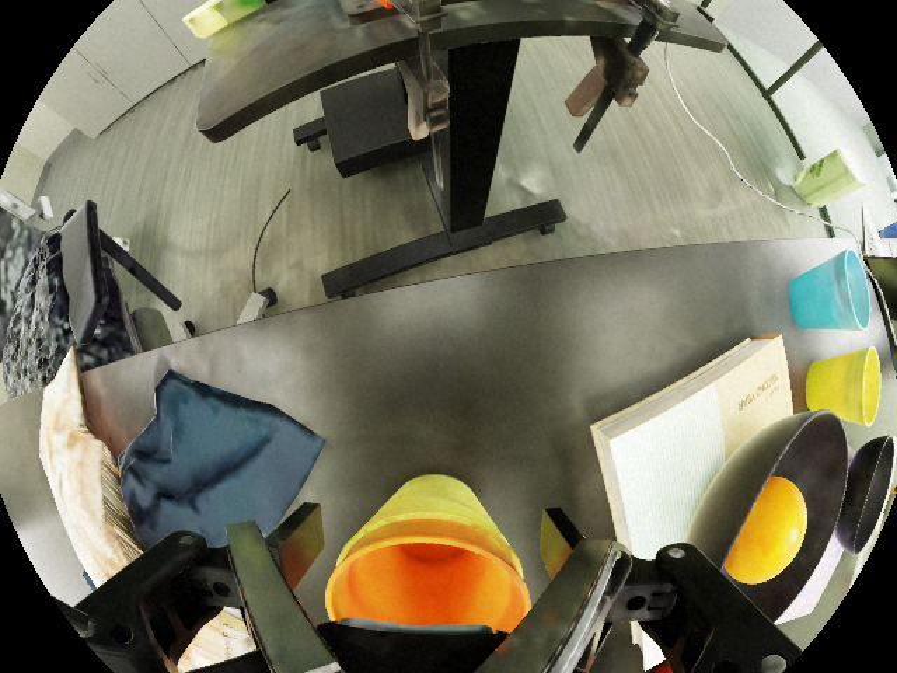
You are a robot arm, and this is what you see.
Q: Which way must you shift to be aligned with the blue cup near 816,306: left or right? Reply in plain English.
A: Confirmed: right.
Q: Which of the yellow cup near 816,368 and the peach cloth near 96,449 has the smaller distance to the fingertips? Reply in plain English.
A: That would be the peach cloth.
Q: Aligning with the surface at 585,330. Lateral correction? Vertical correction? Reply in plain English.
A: 3.8 in to the right and 3.4 in up, then it's aligned.
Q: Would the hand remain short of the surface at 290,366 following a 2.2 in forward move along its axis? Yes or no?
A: Yes.
